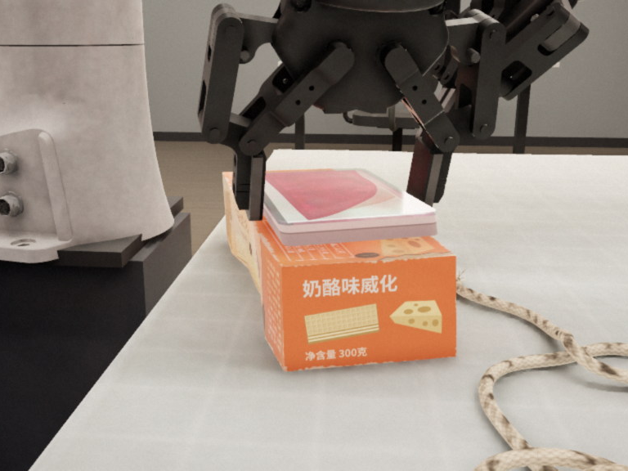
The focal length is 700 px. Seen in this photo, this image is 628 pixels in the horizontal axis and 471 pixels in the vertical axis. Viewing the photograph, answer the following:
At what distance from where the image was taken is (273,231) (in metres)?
0.36

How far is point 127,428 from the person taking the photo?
0.901 ft

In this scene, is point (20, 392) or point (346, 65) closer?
point (346, 65)

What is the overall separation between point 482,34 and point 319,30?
7.9cm

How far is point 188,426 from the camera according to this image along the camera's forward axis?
277 mm

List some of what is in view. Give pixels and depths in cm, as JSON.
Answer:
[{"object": "beige rope", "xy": [525, 455], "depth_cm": 24.0}, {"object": "orange cardboard box", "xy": [332, 284], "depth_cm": 31.5}]

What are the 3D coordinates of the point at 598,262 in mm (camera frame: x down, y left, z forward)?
(19, -194, 487)

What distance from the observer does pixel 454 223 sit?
58.4cm

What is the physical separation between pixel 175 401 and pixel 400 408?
95mm

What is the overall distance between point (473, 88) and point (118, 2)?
0.872 feet

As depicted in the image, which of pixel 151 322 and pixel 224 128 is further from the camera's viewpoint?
pixel 151 322

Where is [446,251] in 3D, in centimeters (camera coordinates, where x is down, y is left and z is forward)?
(0.7, -6.2, 33.1)

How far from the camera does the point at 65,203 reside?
47.4 centimetres

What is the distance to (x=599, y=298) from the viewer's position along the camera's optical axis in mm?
421

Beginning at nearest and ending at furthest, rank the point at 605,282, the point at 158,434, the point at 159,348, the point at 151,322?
the point at 158,434 → the point at 159,348 → the point at 151,322 → the point at 605,282

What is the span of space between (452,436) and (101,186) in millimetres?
317

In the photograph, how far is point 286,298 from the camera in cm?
31.2

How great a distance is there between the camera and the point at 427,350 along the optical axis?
33.7cm
